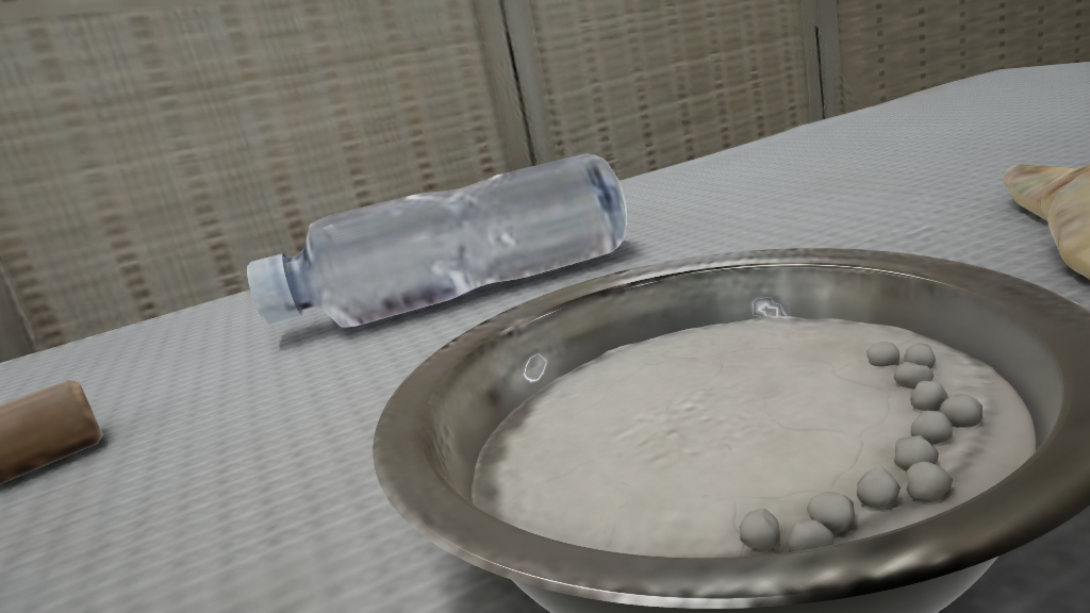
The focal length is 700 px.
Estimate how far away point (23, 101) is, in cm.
48.4
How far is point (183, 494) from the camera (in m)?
0.22
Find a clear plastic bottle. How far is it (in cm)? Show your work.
Pixel: (556, 231)
Edge pixels: (287, 284), (624, 200)
Apparent size = sqrt((624 - 287)^2 + (284 - 200)^2) = 347 px
Real size ≈ 16.5 cm
Distance = focal length * real size / apparent size = 700 * 16.5 / 347 = 33.3 cm
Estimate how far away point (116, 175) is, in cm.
52.1
